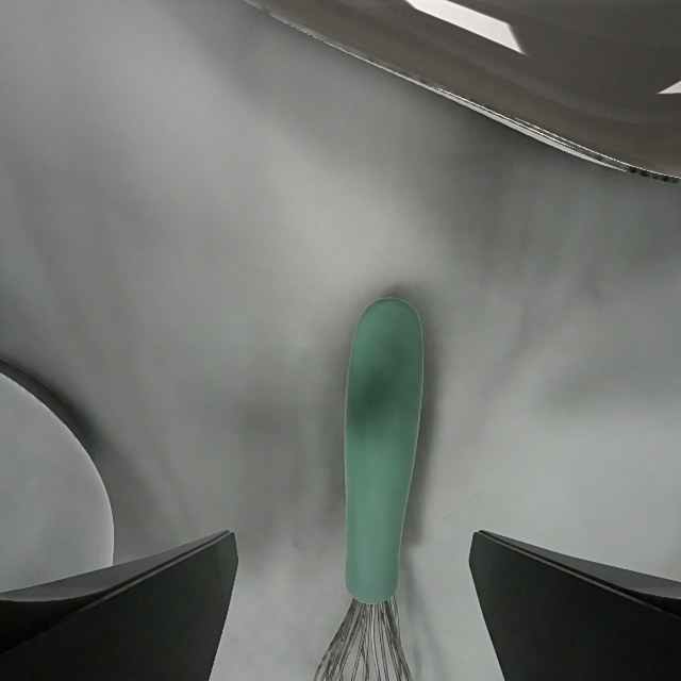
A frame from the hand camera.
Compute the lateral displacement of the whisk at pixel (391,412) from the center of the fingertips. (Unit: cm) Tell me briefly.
1cm right, more or less.
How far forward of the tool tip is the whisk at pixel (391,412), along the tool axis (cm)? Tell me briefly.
Roughly 3cm ahead of the tips.
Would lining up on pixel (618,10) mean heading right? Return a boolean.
true
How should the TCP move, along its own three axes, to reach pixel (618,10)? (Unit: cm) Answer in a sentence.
Go 5cm right, 12cm up and 4cm forward.
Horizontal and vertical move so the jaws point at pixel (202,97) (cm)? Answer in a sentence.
Move 4cm left and 10cm up.
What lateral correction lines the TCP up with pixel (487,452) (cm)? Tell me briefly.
5cm right, approximately.
